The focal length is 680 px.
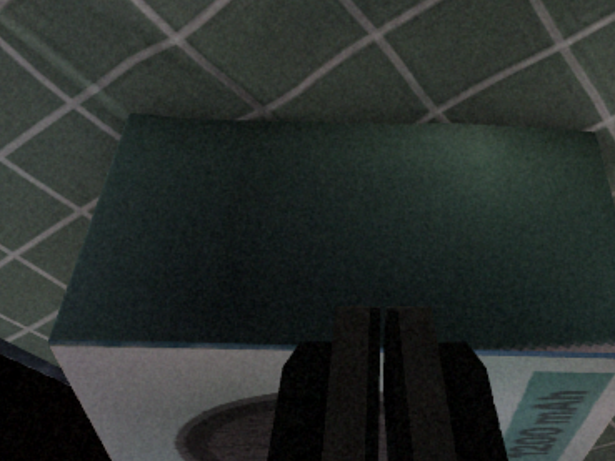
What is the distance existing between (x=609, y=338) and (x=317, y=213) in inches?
3.67

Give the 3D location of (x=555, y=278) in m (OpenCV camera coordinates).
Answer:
(0.074, 0.014, 0.199)

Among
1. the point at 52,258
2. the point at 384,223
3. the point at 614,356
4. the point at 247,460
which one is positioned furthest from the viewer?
the point at 52,258

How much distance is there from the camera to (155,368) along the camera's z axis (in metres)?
0.197

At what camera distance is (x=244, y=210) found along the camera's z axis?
8.57 inches

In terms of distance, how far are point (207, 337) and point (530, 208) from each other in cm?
10.9

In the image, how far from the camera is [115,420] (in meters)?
0.223

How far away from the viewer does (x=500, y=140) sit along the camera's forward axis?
0.237m

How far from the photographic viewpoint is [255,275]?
20.2 centimetres

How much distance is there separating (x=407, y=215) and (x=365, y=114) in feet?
0.151

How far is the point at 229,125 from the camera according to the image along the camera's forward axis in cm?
24.4

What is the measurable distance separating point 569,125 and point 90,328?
0.172 meters

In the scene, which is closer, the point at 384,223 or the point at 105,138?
the point at 384,223

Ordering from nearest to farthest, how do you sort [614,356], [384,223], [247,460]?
1. [614,356]
2. [384,223]
3. [247,460]

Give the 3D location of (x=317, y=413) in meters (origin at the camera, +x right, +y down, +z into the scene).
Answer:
(0.001, 0.024, 0.091)

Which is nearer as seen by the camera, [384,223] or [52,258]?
[384,223]

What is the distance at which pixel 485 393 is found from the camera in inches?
3.61

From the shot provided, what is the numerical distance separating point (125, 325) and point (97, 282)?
0.71 inches

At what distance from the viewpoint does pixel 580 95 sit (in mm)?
230

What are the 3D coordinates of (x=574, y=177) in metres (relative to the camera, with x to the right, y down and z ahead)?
(0.091, -0.018, 0.225)

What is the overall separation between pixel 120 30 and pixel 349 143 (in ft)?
0.271

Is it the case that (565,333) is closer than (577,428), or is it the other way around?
(565,333)

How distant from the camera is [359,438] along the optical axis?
0.271 ft
